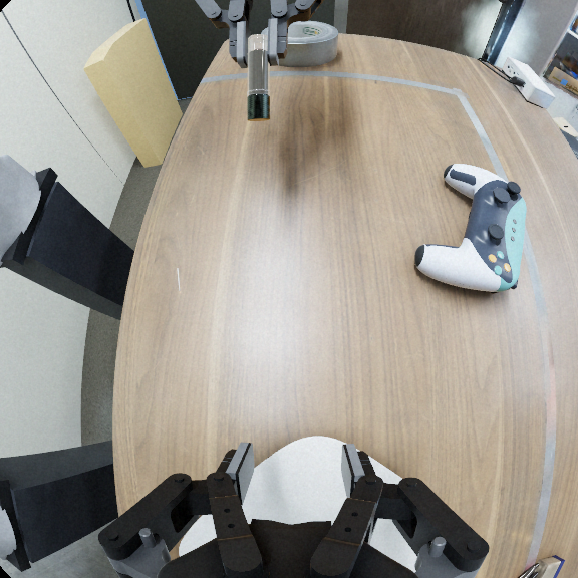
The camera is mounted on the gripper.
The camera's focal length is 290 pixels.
How much do the fingers need to go left or right to get in line with the point at <475, 325>, in inches? Roughly is fine. Say it as you would aloud.
=> Right: seven inches.
relative position of the small dark cylinder wrt fingertips in gripper coords
Measure in inches. Roughly is fine. Say it as you would aloud.
=> Left: one inch, up: nine inches and forward: one inch.
In this wrist-cam shot, is the point at <290, 242> on the left or the right side of the fingers?
=> Left.
does the point at <491, 265> fall within 4 inches of gripper tips
Return a boolean.
=> False
